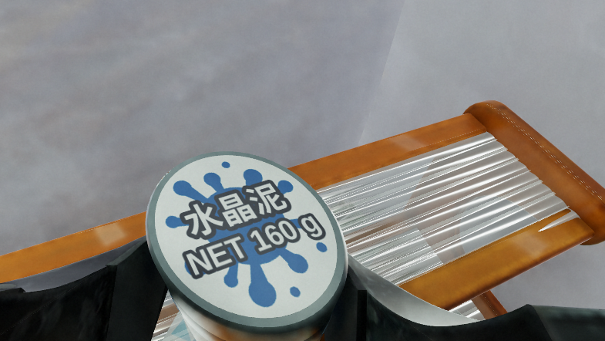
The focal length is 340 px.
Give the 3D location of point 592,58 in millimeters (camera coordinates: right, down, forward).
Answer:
(210, -82, 262)

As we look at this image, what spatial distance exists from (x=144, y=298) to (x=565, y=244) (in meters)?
0.21

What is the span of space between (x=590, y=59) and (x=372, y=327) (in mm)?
289

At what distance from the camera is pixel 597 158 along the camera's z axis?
28.8 cm

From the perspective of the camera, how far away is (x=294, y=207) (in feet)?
0.34

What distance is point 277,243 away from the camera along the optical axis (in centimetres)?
9.7

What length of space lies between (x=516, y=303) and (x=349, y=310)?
0.40 m

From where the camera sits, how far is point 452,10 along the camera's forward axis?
32.2 centimetres

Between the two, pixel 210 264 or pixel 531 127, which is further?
pixel 531 127

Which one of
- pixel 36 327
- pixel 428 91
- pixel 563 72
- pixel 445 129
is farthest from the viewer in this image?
pixel 428 91

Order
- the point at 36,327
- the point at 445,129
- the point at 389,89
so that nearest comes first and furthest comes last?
the point at 36,327
the point at 445,129
the point at 389,89

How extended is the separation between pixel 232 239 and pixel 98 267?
3.5cm

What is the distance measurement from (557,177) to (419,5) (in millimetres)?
217

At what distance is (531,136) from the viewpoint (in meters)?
0.22

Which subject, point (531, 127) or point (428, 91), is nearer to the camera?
point (531, 127)

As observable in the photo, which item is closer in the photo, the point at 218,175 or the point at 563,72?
the point at 218,175

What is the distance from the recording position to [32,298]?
5.8 cm

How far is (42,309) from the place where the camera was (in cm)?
6.1

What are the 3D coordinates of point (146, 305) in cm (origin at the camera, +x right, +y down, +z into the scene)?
(-5.2, 4.5, 11.0)

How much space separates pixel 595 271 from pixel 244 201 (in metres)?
0.37

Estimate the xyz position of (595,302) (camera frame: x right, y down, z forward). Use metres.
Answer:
(0.275, 0.124, 0.338)

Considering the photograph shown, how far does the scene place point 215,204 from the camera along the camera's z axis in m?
0.10

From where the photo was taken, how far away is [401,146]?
0.22 meters
